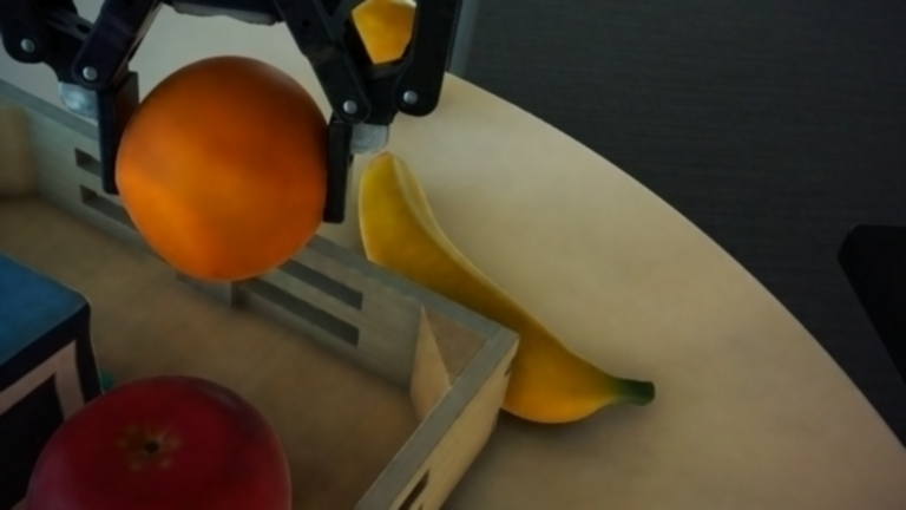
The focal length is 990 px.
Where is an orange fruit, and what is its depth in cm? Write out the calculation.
Pixel: (223, 170)
Edges: (221, 55), (221, 280)
Size in pixels = 280 - 55 = 225 px
Real size: about 7.2 cm
Distance = focal length * real size / size in pixels = 990 * 7.2 / 225 = 31.7 cm
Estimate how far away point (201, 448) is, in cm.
28.0
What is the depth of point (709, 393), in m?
0.428
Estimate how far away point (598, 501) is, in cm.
37.8
